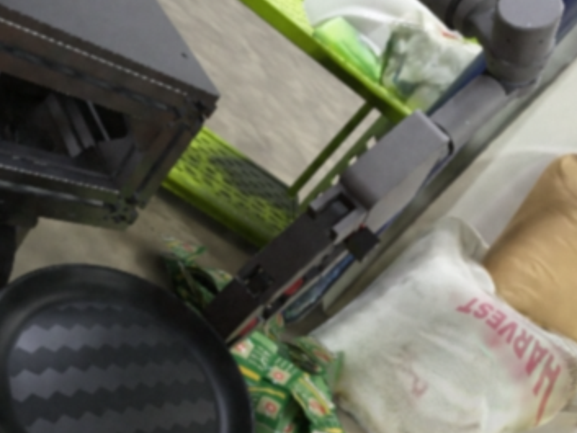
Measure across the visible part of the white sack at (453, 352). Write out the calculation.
Real span ≈ 37.6 cm
Edges: (382, 274), (524, 431)
Apparent span = √((524 - 382)² + (431 - 274)²) = 212 px
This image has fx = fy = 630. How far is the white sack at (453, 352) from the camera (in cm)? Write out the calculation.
Distance from the camera = focal length × real span / apparent span = 630 × 37.6 / 212 = 111.7 cm
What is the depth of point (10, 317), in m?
0.52
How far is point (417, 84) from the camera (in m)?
1.13
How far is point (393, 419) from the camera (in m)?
1.10
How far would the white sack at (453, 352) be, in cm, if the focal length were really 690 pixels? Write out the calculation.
Distance from the camera = focal length × real span / apparent span = 690 × 37.6 / 212 = 122.4 cm
